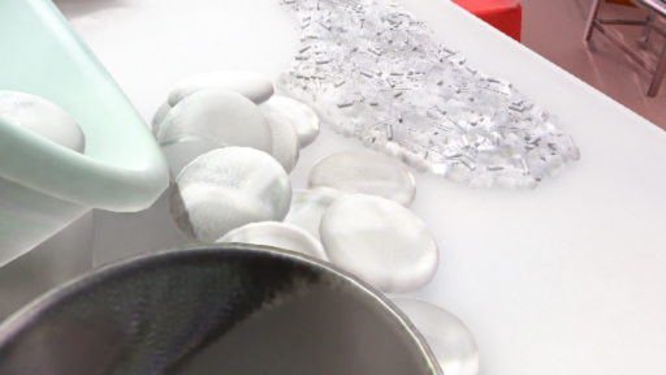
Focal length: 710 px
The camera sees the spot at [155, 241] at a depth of 10.4 in.
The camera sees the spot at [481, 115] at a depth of 13.8 in.
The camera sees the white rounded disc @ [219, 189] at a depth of 10.3 in.
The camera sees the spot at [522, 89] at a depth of 15.1 in.
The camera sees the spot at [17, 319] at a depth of 5.3 in.
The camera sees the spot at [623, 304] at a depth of 9.9 in.
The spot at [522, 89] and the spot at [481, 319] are 7.0 in apart.
